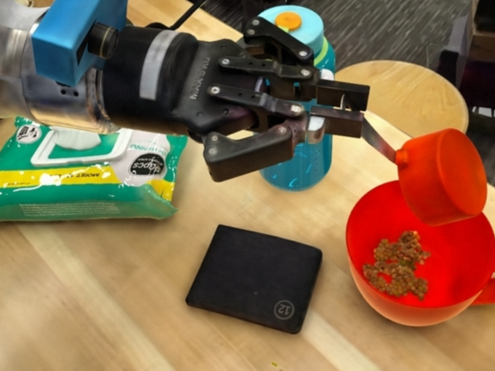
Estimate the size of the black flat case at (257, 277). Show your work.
True size ≈ 12.0 cm
Edges: (202, 262), (312, 293)
Size in the image = √((312 - 202)² + (293 - 262)²) = 114 px
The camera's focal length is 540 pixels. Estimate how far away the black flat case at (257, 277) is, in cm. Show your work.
Distance from the camera = focal length × true size / size in the image = 540 × 12.0 / 114 = 56.8 cm
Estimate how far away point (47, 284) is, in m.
0.567
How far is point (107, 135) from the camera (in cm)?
64.0
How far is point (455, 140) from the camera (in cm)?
41.9
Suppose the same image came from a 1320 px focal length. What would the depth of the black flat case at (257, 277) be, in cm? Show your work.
Distance from the camera = focal length × true size / size in the image = 1320 × 12.0 / 114 = 138.9 cm
